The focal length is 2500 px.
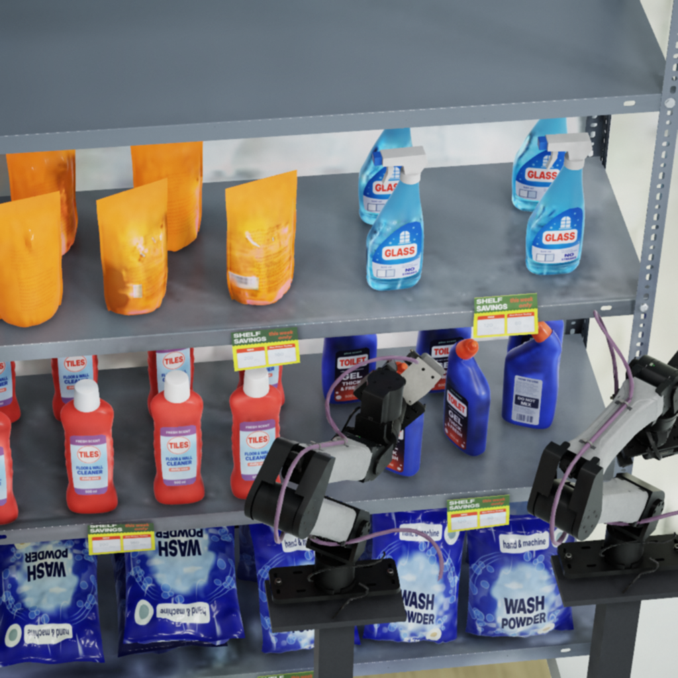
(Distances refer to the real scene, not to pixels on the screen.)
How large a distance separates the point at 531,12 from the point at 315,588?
947 millimetres

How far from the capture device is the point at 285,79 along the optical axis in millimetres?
3644

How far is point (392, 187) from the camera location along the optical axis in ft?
12.989

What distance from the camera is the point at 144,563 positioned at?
14.014 ft

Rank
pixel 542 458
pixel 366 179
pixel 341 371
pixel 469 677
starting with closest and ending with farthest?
pixel 542 458, pixel 366 179, pixel 341 371, pixel 469 677

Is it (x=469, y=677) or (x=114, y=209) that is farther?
(x=469, y=677)

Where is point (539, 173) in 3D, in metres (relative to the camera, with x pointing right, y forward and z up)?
(0.321, 3.990, 0.264)

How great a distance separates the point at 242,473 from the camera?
13.235 feet

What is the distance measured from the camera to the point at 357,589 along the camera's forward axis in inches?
152.45

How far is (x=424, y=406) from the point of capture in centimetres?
392.6

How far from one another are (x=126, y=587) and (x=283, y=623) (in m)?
0.485

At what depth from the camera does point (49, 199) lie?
3.709m

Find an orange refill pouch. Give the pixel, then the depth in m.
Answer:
(252, 246), 3.781 m

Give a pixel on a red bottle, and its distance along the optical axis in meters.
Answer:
[97, 478], 3.988 meters

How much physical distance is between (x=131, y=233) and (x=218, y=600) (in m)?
0.773

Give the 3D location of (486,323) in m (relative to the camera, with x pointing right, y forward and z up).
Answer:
(0.229, 3.865, 0.024)

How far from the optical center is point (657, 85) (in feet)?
11.979

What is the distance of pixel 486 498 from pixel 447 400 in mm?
176

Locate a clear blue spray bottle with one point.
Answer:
(560, 206)

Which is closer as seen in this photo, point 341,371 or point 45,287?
point 45,287
